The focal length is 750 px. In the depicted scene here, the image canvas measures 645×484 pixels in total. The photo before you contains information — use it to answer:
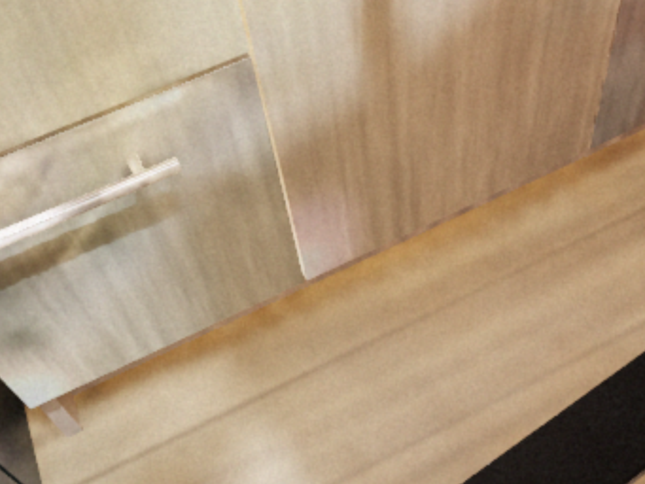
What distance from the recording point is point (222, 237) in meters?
0.678

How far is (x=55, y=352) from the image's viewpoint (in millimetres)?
686

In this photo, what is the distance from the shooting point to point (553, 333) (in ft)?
2.747

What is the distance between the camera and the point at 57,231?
0.586m

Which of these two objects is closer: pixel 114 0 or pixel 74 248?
pixel 114 0

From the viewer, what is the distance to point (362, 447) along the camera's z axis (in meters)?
0.782

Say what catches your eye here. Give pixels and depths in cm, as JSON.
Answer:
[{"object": "cupboard drawer", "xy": [163, 241], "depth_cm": 64.7}]

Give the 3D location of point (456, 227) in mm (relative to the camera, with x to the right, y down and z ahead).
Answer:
(167, -18, 943)

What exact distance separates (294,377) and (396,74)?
37.2 cm

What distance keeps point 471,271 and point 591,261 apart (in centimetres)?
13.8

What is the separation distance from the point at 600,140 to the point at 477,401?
0.324 meters

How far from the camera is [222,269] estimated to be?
2.328 ft

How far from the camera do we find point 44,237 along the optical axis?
23.00 inches

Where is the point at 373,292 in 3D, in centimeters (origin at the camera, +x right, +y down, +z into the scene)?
(6.0, 6.0, 89.8)

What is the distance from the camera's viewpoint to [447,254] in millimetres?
919

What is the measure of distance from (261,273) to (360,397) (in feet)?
0.613

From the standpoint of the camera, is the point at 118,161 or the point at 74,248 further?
the point at 74,248
